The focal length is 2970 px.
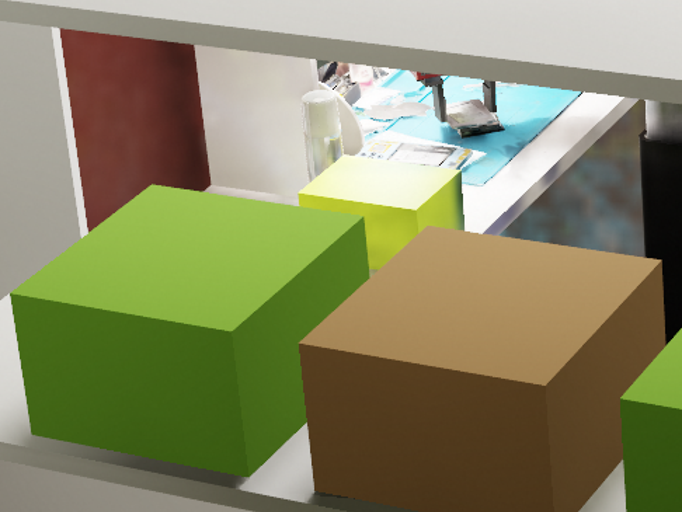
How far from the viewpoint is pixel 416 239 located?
96.02 inches

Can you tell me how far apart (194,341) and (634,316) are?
1.139 ft

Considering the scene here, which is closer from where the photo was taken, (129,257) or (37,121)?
(129,257)

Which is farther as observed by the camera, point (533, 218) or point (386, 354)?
point (533, 218)

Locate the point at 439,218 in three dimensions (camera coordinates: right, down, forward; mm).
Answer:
(129, -49, 3866)

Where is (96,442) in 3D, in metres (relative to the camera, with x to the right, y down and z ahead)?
(-0.201, 0.153, 2.441)

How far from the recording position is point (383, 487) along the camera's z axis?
231.1 cm

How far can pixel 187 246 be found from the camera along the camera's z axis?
2466 millimetres

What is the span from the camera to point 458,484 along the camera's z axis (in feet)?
7.461

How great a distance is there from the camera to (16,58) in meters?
3.498

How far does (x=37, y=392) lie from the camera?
2.449 m

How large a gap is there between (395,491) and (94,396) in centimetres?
27.6

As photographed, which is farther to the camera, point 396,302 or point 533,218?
point 533,218

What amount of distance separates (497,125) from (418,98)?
0.176 m

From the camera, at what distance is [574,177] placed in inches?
186.19

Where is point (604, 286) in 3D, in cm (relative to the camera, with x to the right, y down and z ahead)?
(20.7, 2.4, 233.0)

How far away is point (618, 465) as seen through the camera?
234.1 cm

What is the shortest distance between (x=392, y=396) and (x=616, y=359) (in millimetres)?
182

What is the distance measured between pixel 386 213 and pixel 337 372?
1552mm

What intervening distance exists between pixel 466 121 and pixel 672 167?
31.2cm

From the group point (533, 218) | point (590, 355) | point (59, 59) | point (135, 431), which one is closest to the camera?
point (590, 355)

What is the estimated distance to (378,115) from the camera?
14.116ft

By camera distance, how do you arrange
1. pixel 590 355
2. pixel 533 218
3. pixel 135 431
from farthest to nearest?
pixel 533 218
pixel 135 431
pixel 590 355
